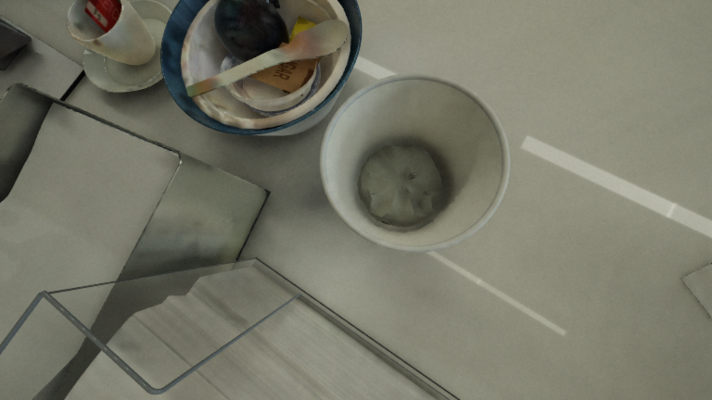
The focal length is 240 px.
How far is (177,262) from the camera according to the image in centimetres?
16.5

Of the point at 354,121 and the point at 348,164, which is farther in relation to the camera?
the point at 348,164

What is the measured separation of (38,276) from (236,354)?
0.13 m

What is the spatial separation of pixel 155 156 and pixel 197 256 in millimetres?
77

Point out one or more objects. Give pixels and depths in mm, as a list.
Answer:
- crumpled napkin [414, 177]: 163 mm
- white espresso cup [122, 44]: 243 mm
- clear napkin holder [158, 345]: 93 mm

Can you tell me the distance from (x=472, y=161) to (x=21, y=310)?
0.27 meters

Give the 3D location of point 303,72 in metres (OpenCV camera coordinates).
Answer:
(-0.049, -0.120, 0.225)

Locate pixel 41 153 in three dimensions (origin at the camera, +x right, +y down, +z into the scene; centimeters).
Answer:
(-22.6, -3.4, 17.1)

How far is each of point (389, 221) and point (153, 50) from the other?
1.102 ft

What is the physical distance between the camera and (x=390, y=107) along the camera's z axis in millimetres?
141

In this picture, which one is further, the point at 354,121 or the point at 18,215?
the point at 18,215

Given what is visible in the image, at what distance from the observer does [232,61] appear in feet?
0.78

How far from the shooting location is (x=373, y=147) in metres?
0.17

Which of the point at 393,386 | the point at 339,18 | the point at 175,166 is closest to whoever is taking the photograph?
the point at 175,166

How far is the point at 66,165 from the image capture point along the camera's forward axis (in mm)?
167

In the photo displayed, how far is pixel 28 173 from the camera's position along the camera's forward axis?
0.17 meters

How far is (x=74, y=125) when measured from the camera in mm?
171

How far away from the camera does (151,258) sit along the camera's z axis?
5.68 inches
